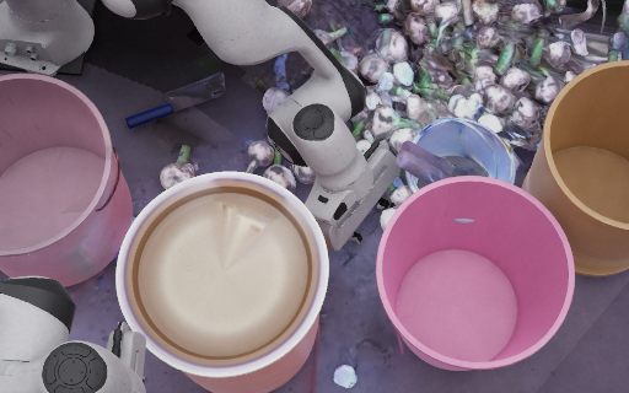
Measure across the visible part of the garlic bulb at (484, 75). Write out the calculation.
True size ≈ 4.4 cm
Opposite edges: (484, 65), (484, 89)
Apparent size = 89 − 65 = 24 px
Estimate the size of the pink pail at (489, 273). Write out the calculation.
True size ≈ 30.1 cm
Opposite edges: (375, 273), (574, 273)
Apparent size = 574 − 375 = 199 px
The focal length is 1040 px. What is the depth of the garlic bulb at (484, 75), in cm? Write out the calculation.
Distance = focal length × true size ÷ apparent size = 1040 × 4.4 ÷ 24 = 190.7 cm
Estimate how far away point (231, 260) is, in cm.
152.3
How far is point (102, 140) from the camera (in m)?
1.78
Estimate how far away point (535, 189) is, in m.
1.72
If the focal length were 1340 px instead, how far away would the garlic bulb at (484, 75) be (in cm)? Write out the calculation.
Distance = focal length × true size ÷ apparent size = 1340 × 4.4 ÷ 24 = 245.7 cm
